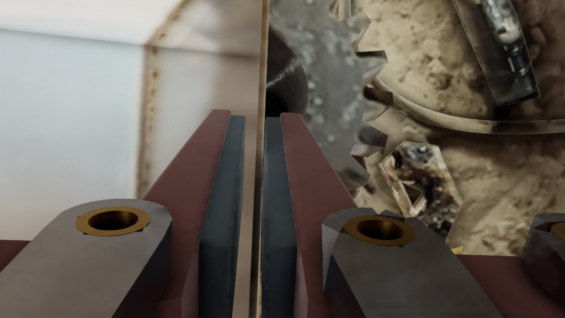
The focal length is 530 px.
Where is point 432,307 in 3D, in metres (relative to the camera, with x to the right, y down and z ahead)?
(0.010, 0.010, 0.034)

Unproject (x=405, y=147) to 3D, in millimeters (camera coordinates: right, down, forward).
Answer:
(83, -8, 357)

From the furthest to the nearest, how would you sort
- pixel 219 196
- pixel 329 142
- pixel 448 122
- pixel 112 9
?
pixel 448 122, pixel 329 142, pixel 112 9, pixel 219 196

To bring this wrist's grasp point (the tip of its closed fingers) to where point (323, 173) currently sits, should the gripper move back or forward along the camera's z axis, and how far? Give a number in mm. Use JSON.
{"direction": "back", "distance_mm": 37}

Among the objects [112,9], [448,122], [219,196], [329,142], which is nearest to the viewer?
[219,196]

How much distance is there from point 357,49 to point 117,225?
1.118ft

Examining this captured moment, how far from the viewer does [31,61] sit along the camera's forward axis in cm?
15.1

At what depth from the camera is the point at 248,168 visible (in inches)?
5.94

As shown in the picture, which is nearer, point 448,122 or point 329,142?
point 329,142

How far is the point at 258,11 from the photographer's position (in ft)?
0.429

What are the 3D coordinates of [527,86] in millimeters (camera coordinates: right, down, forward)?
(168, -50, 362)

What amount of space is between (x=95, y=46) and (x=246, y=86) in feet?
0.148

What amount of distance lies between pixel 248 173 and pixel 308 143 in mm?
64

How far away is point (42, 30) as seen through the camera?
151 mm

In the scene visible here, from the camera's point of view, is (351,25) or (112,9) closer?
(112,9)

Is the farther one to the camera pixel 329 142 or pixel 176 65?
pixel 329 142

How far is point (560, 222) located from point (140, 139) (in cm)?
12.1

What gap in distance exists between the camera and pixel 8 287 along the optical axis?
1.33 inches

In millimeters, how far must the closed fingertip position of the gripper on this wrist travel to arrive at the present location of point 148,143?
50

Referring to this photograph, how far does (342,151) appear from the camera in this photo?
0.201 m

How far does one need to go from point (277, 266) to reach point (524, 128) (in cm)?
36.5

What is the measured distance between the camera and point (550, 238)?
4.5 centimetres

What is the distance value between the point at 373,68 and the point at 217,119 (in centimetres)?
11.8

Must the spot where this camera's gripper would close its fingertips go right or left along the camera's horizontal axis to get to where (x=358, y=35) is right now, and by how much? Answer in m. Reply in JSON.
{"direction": "right", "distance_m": 0.036}

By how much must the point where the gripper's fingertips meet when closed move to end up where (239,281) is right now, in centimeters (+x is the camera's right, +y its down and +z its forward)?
(-0.6, 3.3, 3.5)

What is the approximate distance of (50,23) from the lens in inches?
5.76

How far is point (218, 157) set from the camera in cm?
8.0
